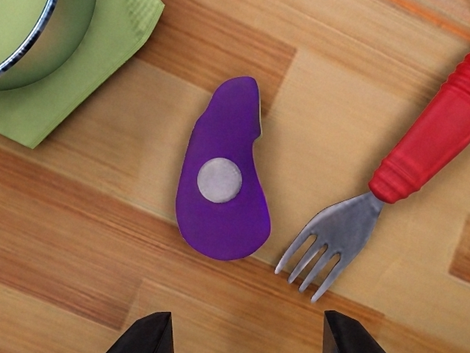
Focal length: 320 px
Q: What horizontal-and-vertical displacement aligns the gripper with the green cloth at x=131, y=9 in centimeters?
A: To center the green cloth at x=131, y=9 on the tool axis, the gripper moves 4.3 cm to the left and 11.7 cm up.
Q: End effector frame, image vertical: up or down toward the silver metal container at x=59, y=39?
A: In image space, the end effector points at the silver metal container after moving up.
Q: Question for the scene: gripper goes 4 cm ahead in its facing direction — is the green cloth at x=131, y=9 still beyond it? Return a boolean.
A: False
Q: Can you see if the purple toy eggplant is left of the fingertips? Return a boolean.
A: True
